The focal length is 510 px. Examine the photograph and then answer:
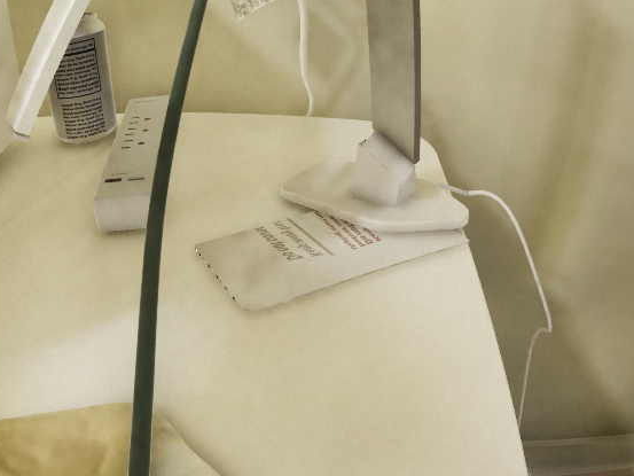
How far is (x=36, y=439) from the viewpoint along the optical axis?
18.8 centimetres

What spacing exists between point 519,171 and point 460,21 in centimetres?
19.7

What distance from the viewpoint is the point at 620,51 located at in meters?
0.491

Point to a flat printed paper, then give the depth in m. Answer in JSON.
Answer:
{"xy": [282, 255], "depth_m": 0.313}

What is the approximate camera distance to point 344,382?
0.235m

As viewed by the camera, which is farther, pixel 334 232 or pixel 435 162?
pixel 435 162

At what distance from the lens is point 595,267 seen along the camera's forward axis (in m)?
0.661

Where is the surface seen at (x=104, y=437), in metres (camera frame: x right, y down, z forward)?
(-0.091, 0.087, 0.195)

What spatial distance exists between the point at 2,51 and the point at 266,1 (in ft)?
0.820

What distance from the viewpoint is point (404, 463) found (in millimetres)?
199

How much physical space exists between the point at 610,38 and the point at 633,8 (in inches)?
1.87

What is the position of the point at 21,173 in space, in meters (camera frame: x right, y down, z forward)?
(-0.266, -0.061, 0.404)

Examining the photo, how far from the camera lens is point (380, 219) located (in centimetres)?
33.7

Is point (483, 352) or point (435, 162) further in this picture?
point (435, 162)

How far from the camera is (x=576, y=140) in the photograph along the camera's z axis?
0.557m

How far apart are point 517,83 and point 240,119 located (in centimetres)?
30.9

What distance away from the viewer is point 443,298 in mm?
290

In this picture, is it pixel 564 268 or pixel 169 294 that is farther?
pixel 564 268
